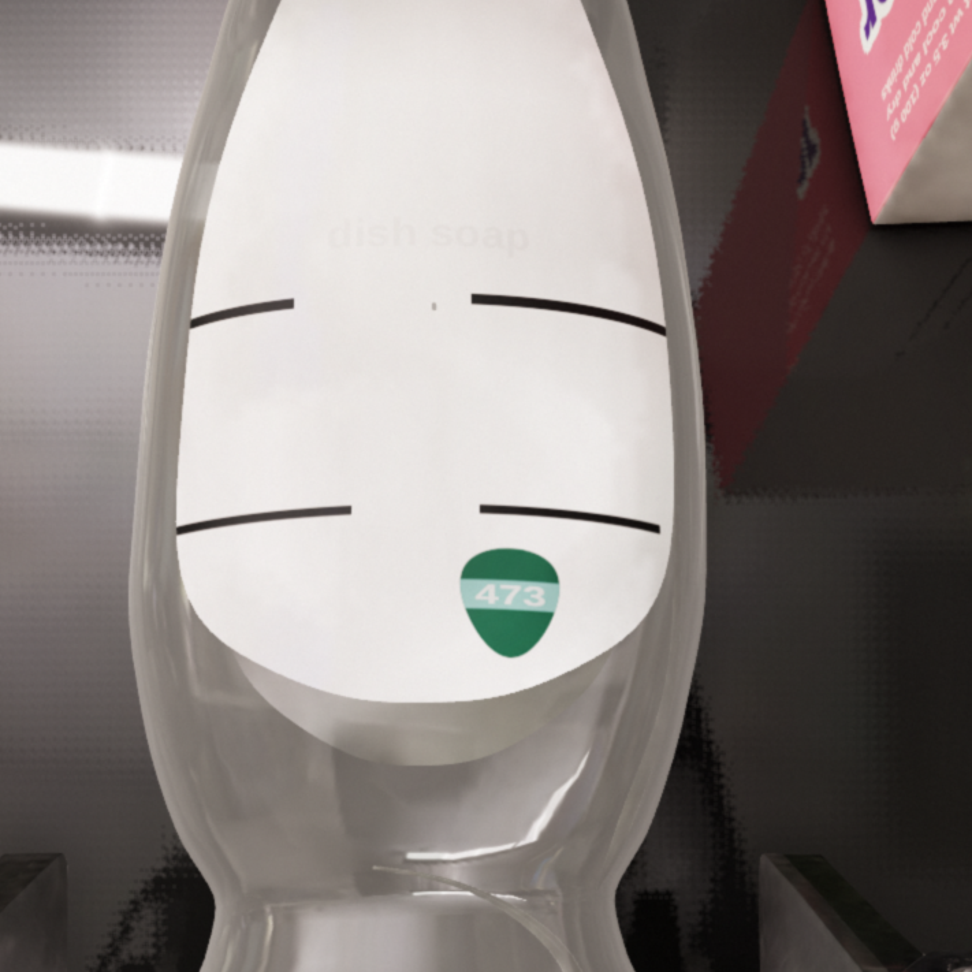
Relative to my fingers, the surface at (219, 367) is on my left.
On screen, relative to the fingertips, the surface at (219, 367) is higher.
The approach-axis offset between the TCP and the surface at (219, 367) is 1.5 cm.
